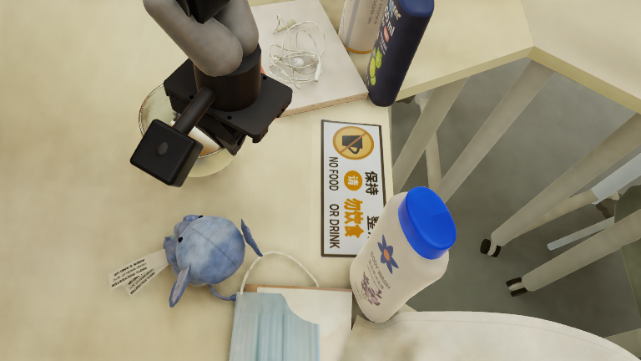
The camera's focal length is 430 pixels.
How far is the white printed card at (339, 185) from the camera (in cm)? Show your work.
Actual span ≈ 9.9 cm
Edges: (310, 185), (385, 185)
Span in pixels = 385 − 310 = 75 px
Depth = focal length × actual span / span in pixels = 430 × 9.9 / 75 = 56.8 cm
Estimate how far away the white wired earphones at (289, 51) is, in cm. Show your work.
Actual span ≈ 7.4 cm
Edges: (268, 47), (320, 58)
Span in pixels = √((320 − 268)² + (58 − 47)²) = 53 px
Depth = focal length × actual span / span in pixels = 430 × 7.4 / 53 = 60.0 cm
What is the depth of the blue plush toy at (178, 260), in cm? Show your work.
Actual span ≈ 12.6 cm
Edges: (121, 266), (244, 255)
Span in pixels = √((244 − 121)² + (266 − 255)²) = 123 px
Depth = focal length × actual span / span in pixels = 430 × 12.6 / 123 = 44.0 cm
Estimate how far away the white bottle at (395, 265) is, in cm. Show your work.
Actual span ≈ 6.7 cm
Edges: (370, 233), (417, 292)
Span in pixels = √((417 − 370)² + (292 − 233)²) = 75 px
Depth = focal length × actual span / span in pixels = 430 × 6.7 / 75 = 38.4 cm
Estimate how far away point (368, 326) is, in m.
0.461
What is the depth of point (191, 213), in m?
0.517
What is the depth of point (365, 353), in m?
0.443
